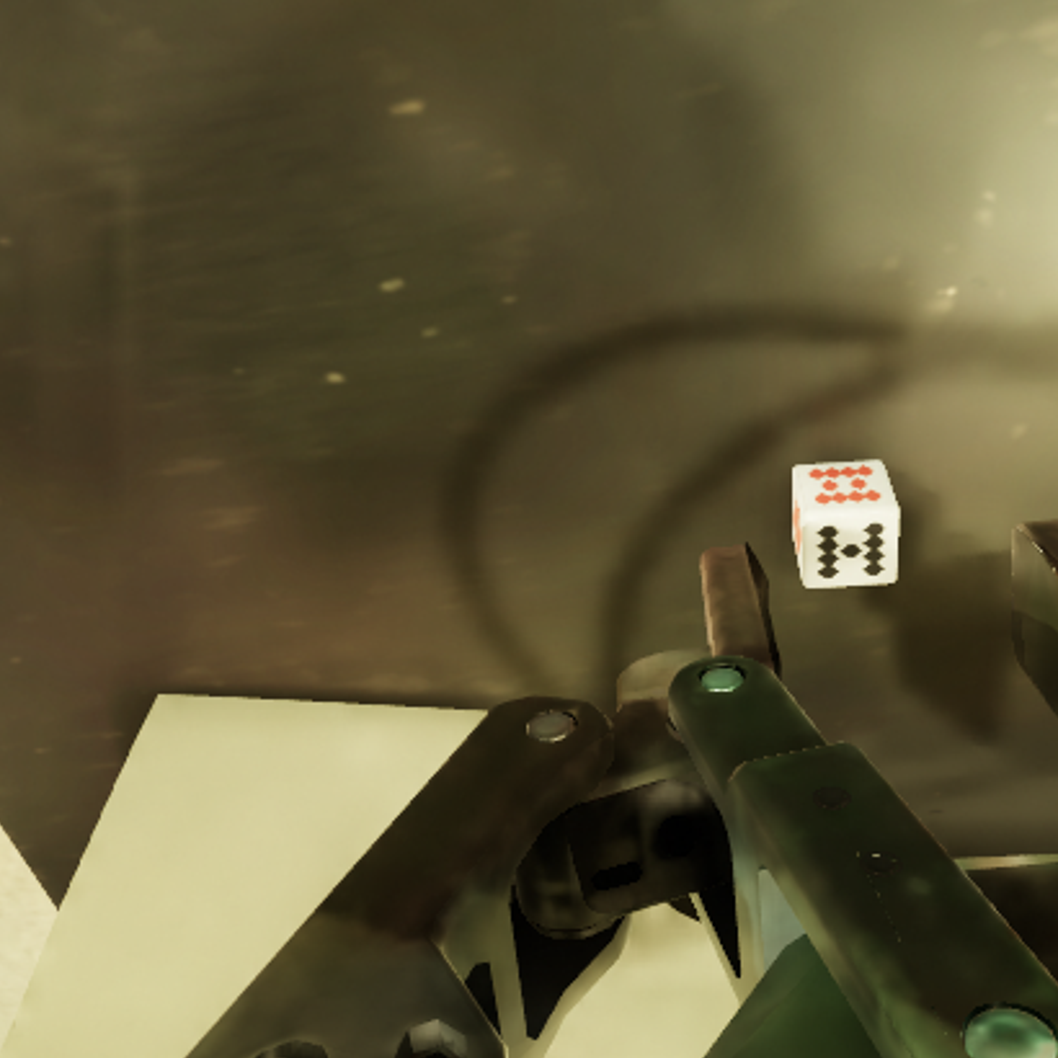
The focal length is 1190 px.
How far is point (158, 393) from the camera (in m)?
0.196
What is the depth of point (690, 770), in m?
0.121
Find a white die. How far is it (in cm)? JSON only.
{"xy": [839, 494], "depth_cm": 19.5}
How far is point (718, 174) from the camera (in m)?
0.178
